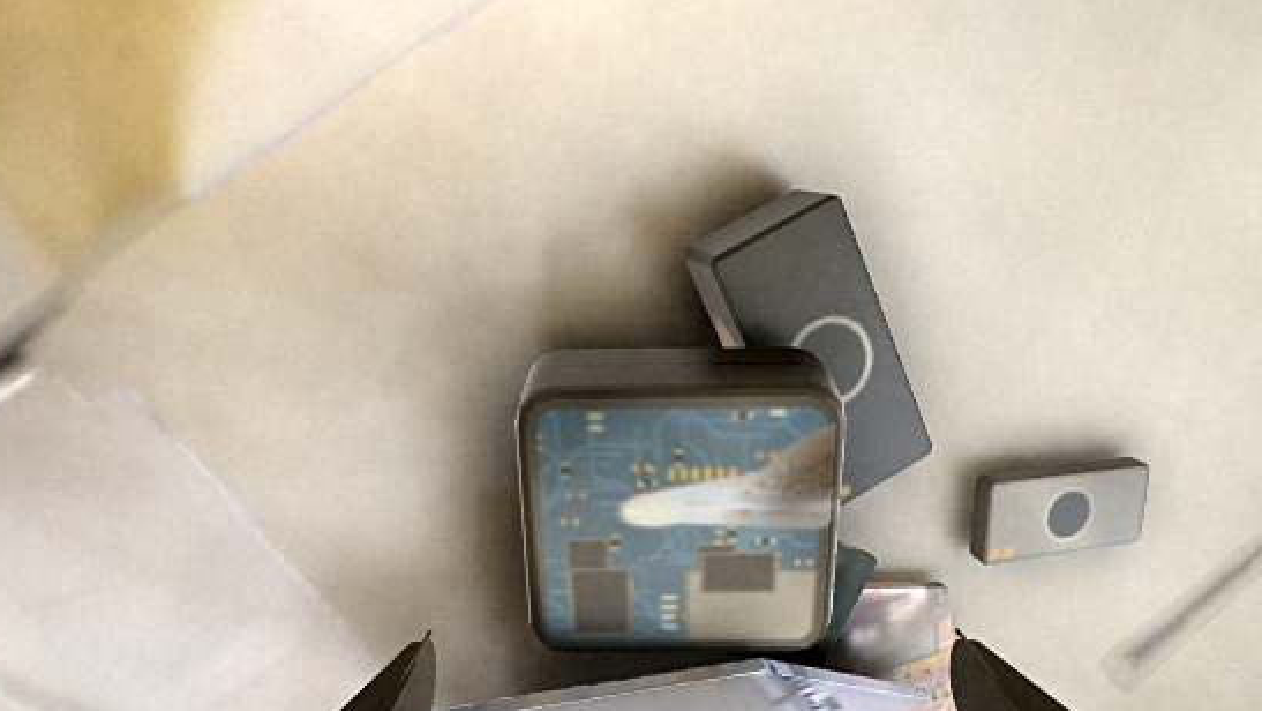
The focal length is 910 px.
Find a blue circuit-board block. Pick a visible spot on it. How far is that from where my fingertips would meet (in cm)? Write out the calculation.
Where the fingertips would meet: at (688, 641), depth: about 9.7 cm
Blue circuit-board block: at (619, 481), depth: about 11.1 cm
Ahead = object depth - fingertip depth = 11.1 - 9.7 = 1.4 cm
Right of the fingertips: about -0.8 cm
Down from the fingertips: about -1.5 cm
Total distance = sqrt(ahead^2 + right^2 + down^2) = sqrt(1.4^2 + (-0.8)^2 + (-1.5)^2) = 2.2 cm
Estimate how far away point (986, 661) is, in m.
0.088
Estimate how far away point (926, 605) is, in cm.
15.1
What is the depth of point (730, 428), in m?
0.108
